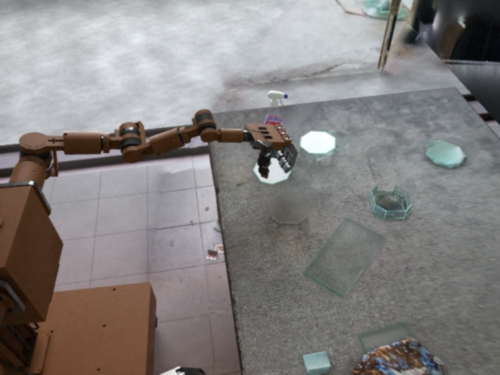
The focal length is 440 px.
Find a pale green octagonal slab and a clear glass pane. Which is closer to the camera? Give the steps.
Pale green octagonal slab: pixel (444, 156), depth ~ 184.3 cm
Clear glass pane: pixel (376, 338), depth ~ 130.4 cm
Depths: 130.4 < 184.3
Closer to the camera: clear glass pane
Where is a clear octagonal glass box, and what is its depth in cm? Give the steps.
Position in the image: (397, 201)
Opposite edges: (369, 201), (411, 201)
Span in the image = 411 - 369 = 42 px
Physical span ~ 15.3 cm
Depth = focal length * physical span / span in the image = 440 * 15.3 / 42 = 160.3 cm
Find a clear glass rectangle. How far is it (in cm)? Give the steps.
Position in the image: (339, 262)
Opposite edges: (325, 242), (363, 268)
Span in the image = sqrt((363 - 325)**2 + (268 - 242)**2) = 46 px
Physical span ~ 15.5 cm
Depth = focal length * physical span / span in the image = 440 * 15.5 / 46 = 148.3 cm
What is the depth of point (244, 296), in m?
1.417
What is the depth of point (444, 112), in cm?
207.5
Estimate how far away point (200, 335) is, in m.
2.146
